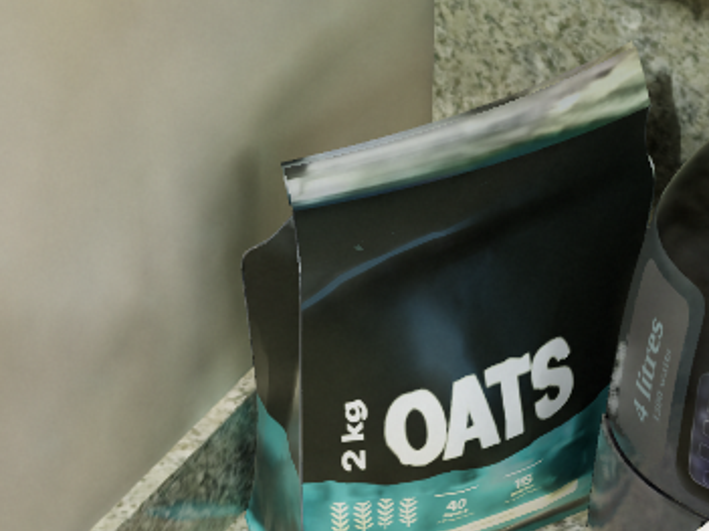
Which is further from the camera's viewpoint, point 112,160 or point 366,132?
point 366,132

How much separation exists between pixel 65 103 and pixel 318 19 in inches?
10.93

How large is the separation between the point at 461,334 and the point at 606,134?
0.164 metres

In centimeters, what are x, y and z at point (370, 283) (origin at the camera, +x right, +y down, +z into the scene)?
(1.0, 1.2, 153.7)

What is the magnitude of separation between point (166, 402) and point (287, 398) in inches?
3.28

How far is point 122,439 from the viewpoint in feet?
5.152

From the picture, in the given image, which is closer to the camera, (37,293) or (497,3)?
(37,293)

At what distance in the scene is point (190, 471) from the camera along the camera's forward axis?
1.634 metres

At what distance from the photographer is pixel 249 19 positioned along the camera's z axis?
1.526 m

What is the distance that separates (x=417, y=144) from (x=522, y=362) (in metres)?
0.182

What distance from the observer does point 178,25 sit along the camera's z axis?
4.773 ft

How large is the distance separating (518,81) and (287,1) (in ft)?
0.820

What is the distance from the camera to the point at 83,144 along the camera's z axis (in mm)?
1408

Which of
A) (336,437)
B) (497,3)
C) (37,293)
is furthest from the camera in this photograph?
(497,3)

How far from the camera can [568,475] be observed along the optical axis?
1680 mm

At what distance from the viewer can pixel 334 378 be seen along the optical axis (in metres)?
1.557

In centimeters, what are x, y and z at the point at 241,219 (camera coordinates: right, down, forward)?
(-7.5, -3.1, 160.9)

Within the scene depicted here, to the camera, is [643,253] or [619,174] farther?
[619,174]

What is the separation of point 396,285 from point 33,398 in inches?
9.79

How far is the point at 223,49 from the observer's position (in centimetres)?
151.1

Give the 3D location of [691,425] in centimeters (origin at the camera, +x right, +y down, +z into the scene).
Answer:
(20.3, 9.6, 145.8)

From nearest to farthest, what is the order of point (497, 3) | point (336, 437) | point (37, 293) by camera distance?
point (37, 293) → point (336, 437) → point (497, 3)

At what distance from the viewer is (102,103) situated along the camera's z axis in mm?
1410
